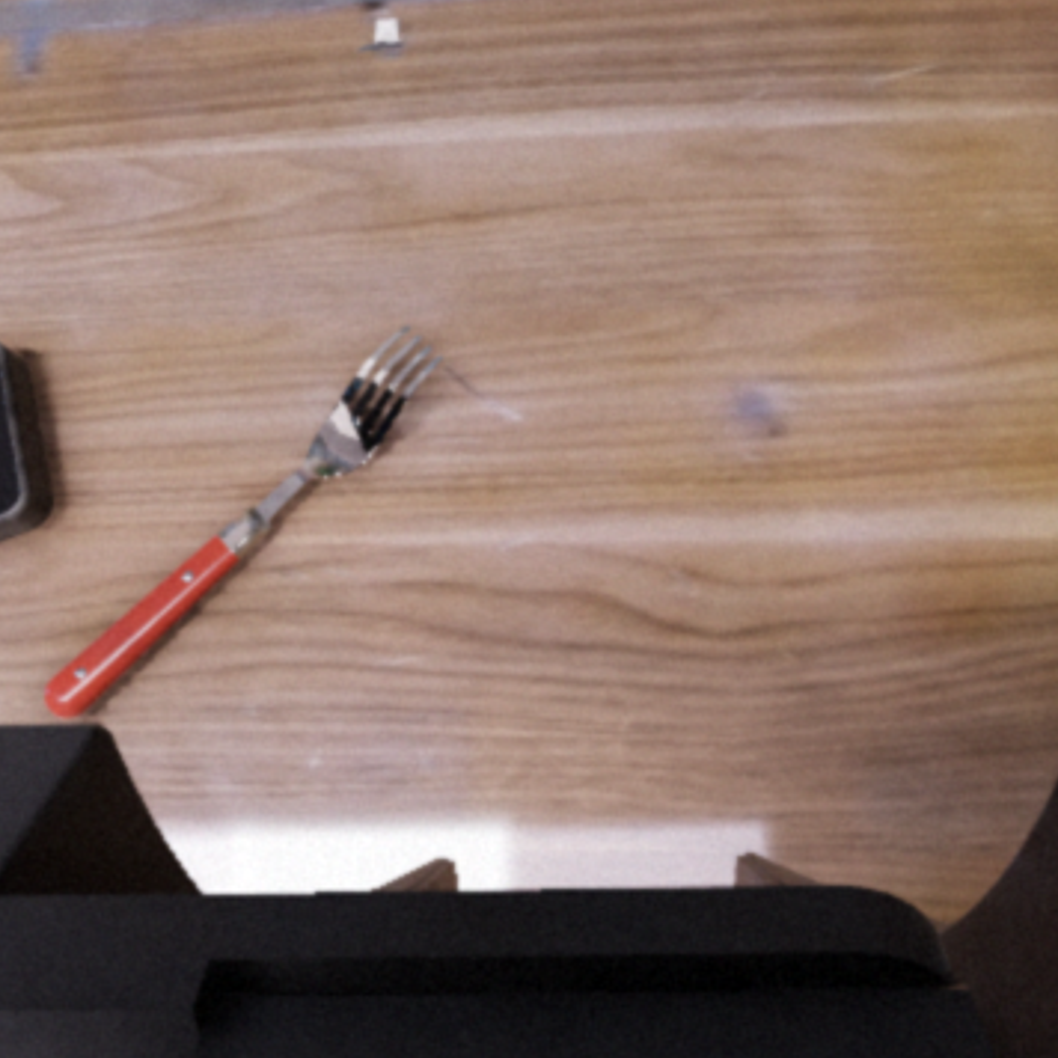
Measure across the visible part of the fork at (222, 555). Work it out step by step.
Real size: about 18.9 cm
Endpoints: (61, 718), (430, 345)
Apparent size = sqrt((430 - 61)^2 + (718 - 345)^2) = 525 px
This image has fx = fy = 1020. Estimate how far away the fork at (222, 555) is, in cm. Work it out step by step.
Distance = focal length * real size / apparent size = 1020 * 18.9 / 525 = 36.7 cm
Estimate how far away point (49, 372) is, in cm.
42.2
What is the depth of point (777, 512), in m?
0.377
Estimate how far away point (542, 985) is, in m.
0.040
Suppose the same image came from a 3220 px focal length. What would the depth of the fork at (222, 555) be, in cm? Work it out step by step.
Distance = focal length * real size / apparent size = 3220 * 18.9 / 525 = 115.9 cm
